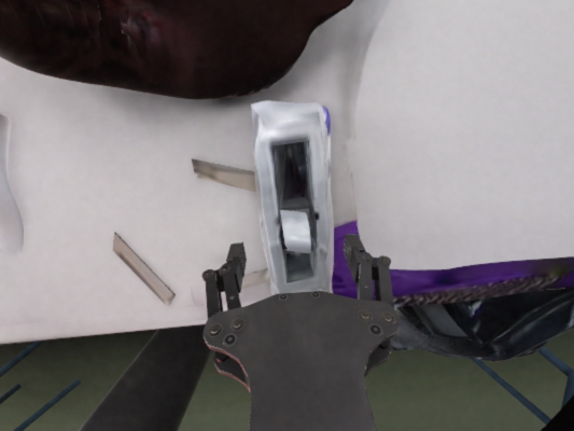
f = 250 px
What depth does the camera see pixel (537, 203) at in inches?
Roughly 10.8 inches from the viewpoint.
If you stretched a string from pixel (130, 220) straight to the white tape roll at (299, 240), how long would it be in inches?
I get 8.7 inches.
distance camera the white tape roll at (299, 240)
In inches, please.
It's about 8.0 inches away.
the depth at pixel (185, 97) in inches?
That's 9.1 inches.
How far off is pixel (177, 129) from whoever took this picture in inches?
I'd say 10.7 inches.
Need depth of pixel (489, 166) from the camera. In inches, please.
Approximately 10.5 inches.
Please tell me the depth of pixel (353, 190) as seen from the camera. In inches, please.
The depth is 11.0 inches.
